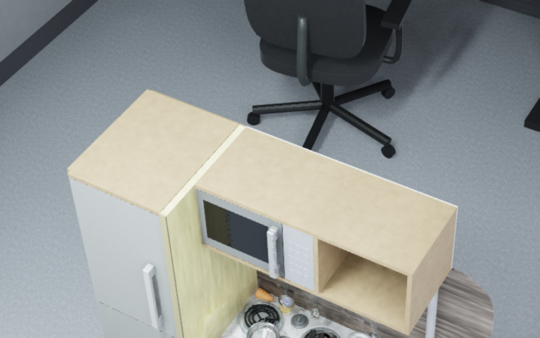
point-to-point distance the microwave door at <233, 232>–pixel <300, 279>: 0.21 m.
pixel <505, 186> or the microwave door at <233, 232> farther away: Pixel <505, 186>.
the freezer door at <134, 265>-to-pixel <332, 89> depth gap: 1.61 m.
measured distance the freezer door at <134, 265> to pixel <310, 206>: 0.55 m.
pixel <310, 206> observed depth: 2.98 m.
